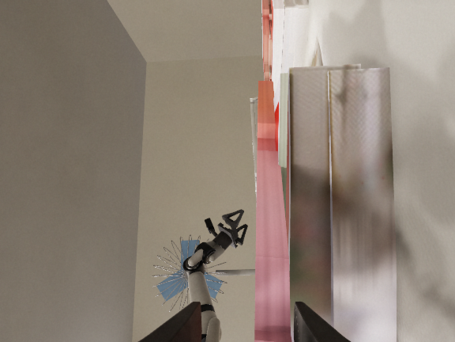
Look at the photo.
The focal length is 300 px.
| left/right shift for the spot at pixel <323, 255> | 39 mm to the right. |
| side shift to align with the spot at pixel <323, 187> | 38 mm to the right. |
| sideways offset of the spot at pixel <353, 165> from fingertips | 52 mm to the right. |
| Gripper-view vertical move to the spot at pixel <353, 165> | Up. |
